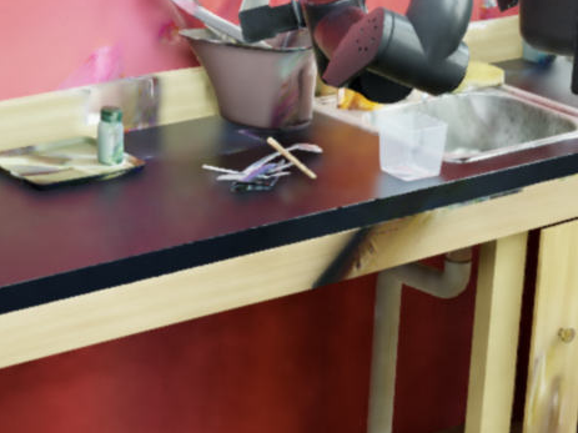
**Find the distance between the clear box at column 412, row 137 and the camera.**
Somewhere near 2.99 meters.

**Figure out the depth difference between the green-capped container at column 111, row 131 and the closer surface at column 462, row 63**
Something like 0.54 meters.

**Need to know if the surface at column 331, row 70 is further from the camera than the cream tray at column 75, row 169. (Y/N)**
N

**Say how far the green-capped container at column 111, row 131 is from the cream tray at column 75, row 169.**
The distance is about 0.08 meters.

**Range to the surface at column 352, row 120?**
3.28 meters.

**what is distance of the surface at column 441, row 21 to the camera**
The camera is 2.41 meters from the surface at column 441, row 21.

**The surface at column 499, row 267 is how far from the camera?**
3.19 meters or so.

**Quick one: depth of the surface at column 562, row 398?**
About 3.34 meters.

